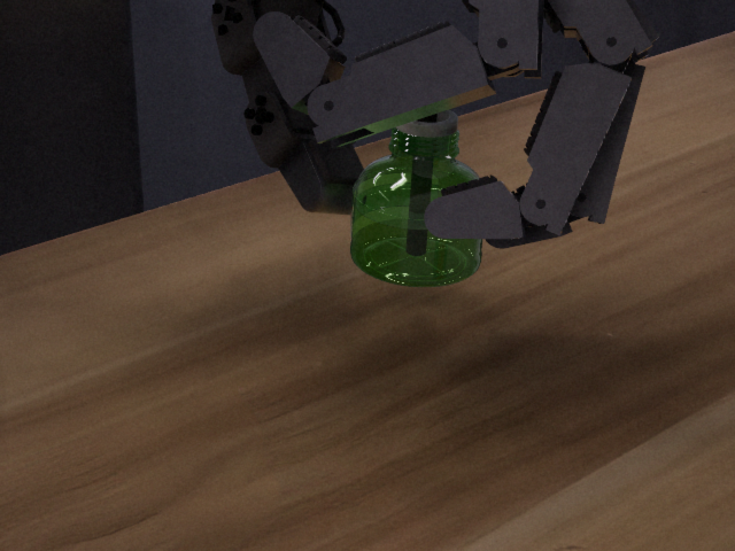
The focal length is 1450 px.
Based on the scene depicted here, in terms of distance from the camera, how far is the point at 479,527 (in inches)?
15.05

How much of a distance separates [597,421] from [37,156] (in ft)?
1.574

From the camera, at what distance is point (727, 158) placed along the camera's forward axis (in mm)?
637

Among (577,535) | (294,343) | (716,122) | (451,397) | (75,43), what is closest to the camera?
(577,535)

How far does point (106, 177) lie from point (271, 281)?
36.4 centimetres

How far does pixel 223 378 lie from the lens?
456mm

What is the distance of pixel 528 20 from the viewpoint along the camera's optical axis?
40.2 centimetres

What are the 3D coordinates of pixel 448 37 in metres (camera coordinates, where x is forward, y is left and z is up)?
(0.406, -0.023, 0.067)

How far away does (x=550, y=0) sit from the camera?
0.430 m

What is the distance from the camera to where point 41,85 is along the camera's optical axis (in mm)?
810

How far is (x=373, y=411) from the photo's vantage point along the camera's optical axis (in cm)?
43.7

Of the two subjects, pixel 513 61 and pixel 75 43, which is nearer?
pixel 513 61

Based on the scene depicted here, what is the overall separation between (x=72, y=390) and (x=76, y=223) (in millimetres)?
420

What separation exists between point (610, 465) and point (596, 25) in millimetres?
129

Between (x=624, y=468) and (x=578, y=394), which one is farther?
(x=578, y=394)

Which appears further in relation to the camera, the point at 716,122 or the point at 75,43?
the point at 75,43

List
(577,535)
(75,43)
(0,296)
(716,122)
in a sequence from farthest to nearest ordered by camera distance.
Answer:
1. (75,43)
2. (716,122)
3. (0,296)
4. (577,535)

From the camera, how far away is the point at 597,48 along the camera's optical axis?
0.429 m

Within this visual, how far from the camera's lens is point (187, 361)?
466 mm

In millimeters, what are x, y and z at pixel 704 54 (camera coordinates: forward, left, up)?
(786, -182, 119)

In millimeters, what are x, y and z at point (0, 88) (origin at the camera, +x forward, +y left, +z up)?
(793, 200, 102)

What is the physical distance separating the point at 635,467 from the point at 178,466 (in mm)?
129

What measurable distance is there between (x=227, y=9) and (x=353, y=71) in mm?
120
